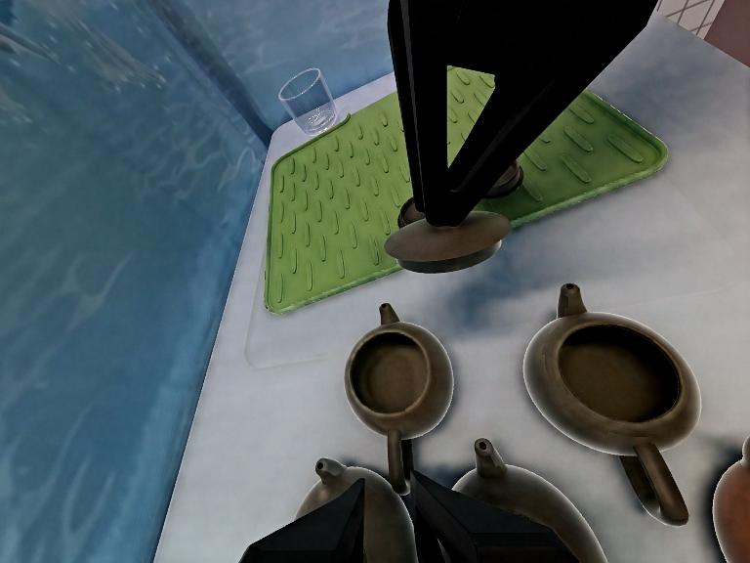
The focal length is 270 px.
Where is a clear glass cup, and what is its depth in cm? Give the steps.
Pixel: (316, 111)
Opposite edges: (294, 76), (328, 128)
Size in the image = sqrt((328 - 294)^2 + (128 - 76)^2) = 62 px
Physical size ≈ 9.7 cm
Depth = focal length * physical size / size in the image = 270 * 9.7 / 62 = 42.2 cm
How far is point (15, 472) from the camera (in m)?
0.170
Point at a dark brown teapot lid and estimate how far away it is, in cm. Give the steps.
Pixel: (423, 255)
Opposite edges: (386, 252), (506, 234)
Size in the image = sqrt((506 - 386)^2 + (252 - 234)^2) = 121 px
Physical size ≈ 5.1 cm
Depth = focal length * physical size / size in the image = 270 * 5.1 / 121 = 11.4 cm
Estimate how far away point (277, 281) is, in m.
0.315
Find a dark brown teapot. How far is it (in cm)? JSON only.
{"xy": [640, 373], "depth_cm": 16.0}
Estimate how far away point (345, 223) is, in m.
0.322
